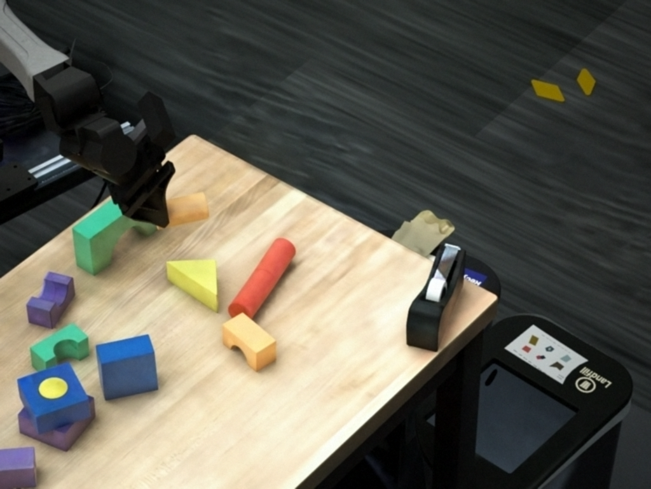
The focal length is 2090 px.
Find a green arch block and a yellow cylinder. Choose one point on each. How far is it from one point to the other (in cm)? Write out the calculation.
Green arch block: at (57, 346), depth ≈ 292.8 cm
Yellow cylinder: at (53, 387), depth ≈ 281.0 cm
Difference in the image plane ≈ 5.1 cm
Depth difference = 292.8 - 281.0 = 11.8 cm
Distance = sqrt(difference in the image plane^2 + depth difference^2) = sqrt(5.1^2 + 11.8^2) = 12.9 cm
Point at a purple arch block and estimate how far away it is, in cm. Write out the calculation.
Position in the image: (54, 307)
Opposite edges: (34, 324), (66, 275)
Size in the image = sqrt((66 - 34)^2 + (324 - 275)^2) = 59 px
Real size ≈ 8.5 cm
Depth = focal length * real size / size in the image = 2090 * 8.5 / 59 = 301.1 cm
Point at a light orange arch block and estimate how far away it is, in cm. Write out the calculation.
Position in the image: (255, 356)
Opposite edges: (226, 322), (272, 362)
Size in the image = sqrt((272 - 226)^2 + (362 - 322)^2) = 61 px
Real size ≈ 8.6 cm
Depth = focal length * real size / size in the image = 2090 * 8.6 / 61 = 294.7 cm
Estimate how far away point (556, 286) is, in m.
4.472
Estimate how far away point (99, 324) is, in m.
3.004
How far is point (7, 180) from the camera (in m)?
3.339
